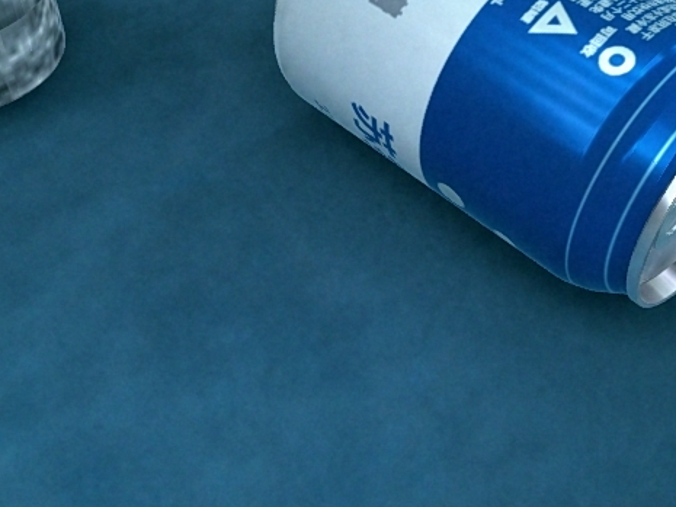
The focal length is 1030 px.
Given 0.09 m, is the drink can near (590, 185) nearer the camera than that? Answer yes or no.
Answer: no
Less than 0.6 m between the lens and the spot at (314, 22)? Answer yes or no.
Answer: yes
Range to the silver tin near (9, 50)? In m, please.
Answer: 0.281 m
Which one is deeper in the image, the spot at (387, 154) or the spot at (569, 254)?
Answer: the spot at (387, 154)
